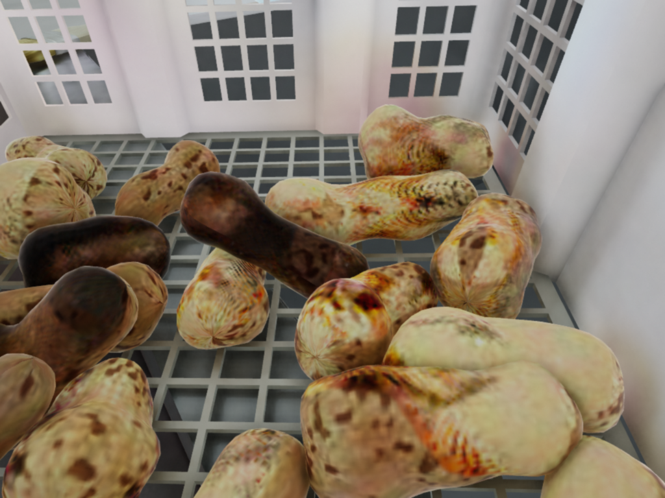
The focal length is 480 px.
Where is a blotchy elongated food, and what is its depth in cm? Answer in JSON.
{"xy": [405, 423], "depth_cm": 10.9}
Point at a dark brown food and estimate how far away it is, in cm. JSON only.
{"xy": [236, 204], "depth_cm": 16.2}
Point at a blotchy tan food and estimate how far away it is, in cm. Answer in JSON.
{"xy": [460, 271], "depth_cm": 15.7}
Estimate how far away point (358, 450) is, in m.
0.109
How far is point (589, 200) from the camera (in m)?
0.170
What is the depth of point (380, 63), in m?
0.284
